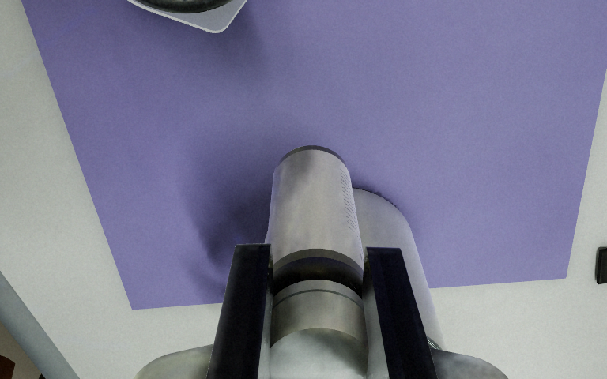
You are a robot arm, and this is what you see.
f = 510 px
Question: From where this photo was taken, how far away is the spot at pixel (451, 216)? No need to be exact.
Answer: 28 cm

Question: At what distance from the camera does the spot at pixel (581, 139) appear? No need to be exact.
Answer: 25 cm

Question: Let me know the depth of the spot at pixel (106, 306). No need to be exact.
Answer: 32 cm

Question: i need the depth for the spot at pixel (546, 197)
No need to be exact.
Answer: 27 cm

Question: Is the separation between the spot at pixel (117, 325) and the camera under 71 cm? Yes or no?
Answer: yes

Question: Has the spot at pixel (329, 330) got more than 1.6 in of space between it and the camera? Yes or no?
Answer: yes

